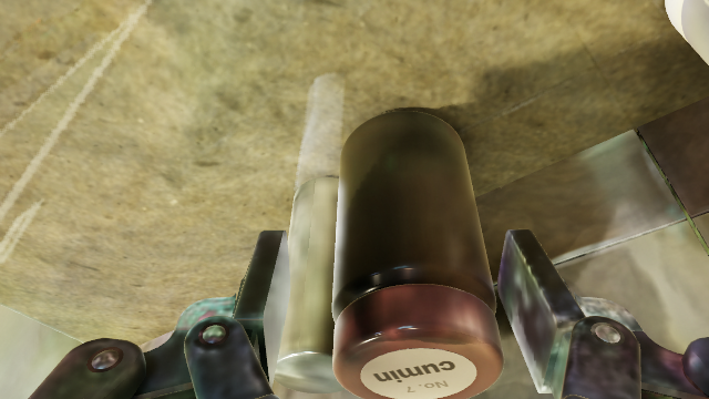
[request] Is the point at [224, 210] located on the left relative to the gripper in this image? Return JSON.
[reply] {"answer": true}
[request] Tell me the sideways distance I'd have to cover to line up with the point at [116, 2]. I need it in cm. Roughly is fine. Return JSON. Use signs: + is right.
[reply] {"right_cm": -8}
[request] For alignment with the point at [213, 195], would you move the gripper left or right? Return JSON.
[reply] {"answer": "left"}
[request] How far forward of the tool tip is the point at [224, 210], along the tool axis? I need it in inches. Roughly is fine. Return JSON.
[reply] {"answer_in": 3}
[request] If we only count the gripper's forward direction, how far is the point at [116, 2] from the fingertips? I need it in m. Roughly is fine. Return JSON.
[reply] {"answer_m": 0.04}
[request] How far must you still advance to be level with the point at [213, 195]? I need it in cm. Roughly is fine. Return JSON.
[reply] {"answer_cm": 7}
